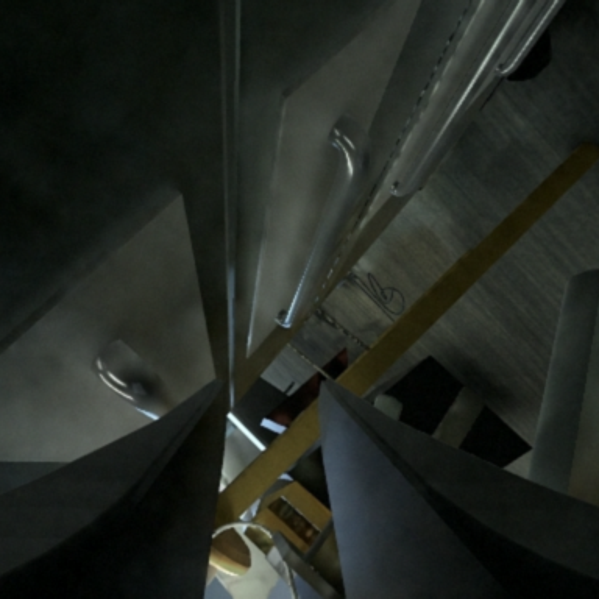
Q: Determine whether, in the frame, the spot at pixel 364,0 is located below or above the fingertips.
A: above
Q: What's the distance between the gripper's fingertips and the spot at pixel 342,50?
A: 0.078 metres
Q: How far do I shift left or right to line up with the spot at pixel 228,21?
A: left by 0.007 metres
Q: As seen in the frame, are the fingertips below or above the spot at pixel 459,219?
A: below
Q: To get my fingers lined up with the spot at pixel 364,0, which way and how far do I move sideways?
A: right by 0.018 metres
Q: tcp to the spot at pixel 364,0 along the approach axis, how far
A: 0.041 metres
